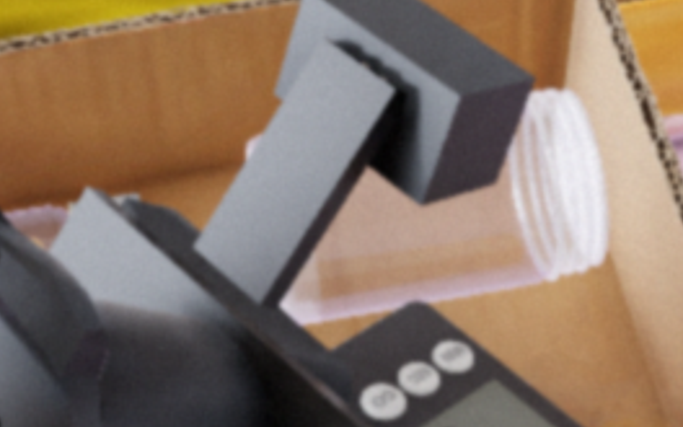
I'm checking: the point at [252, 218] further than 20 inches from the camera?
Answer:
nope
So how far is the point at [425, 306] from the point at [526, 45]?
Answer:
3.8 inches
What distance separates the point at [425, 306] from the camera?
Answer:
18.5 inches
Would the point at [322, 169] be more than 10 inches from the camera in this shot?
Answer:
yep
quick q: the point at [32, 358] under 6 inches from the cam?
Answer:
nope
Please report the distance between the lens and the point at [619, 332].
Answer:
19.5 inches
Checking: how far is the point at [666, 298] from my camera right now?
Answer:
18.2 inches
